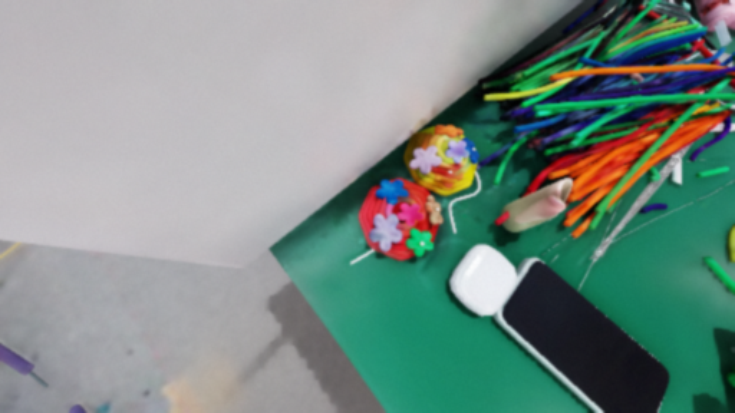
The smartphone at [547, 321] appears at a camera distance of 205 mm.
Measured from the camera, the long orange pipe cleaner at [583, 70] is 238 mm away.
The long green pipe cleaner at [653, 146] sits 239 mm from the camera.
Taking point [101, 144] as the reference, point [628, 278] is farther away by 171 mm.
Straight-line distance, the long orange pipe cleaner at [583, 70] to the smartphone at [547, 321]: 259 mm.
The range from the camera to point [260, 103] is 91 mm.
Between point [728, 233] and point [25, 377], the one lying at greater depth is point [25, 377].
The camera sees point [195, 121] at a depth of 78 mm.
